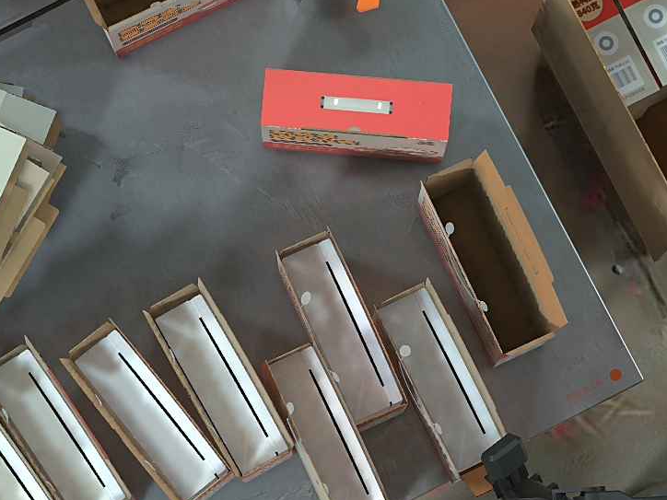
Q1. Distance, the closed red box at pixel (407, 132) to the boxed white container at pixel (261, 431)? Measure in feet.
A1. About 1.6 ft.

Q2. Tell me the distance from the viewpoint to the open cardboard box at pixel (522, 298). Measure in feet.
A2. About 15.2 ft.

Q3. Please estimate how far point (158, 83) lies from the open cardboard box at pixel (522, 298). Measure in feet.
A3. About 2.2 ft.

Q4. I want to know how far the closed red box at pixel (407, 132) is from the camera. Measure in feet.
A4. About 14.7 ft.

